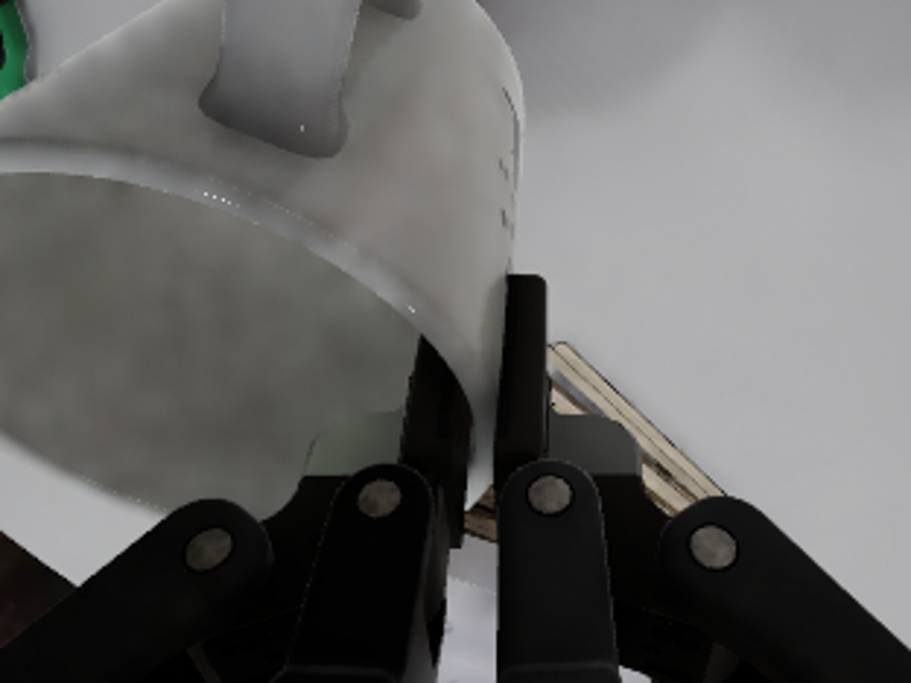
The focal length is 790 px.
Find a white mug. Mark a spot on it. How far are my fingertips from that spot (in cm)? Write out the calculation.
Where the fingertips would meet: pixel (492, 317), depth ≈ 13.5 cm
White mug: pixel (328, 164), depth ≈ 9.8 cm
Forward = object depth - fingertip depth = 9.8 - 13.5 = -3.7 cm
Right of the fingertips ≈ -1.8 cm
Down from the fingertips ≈ -2.3 cm
Straight-line distance = √(forward² + right² + down²) = √((-3.7)² + (-1.8)² + (-2.3)²) = 4.7 cm
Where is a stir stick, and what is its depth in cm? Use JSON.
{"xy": [664, 442], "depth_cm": 31.6}
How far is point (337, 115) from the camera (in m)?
0.097
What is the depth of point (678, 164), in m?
0.237
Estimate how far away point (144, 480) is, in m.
0.149
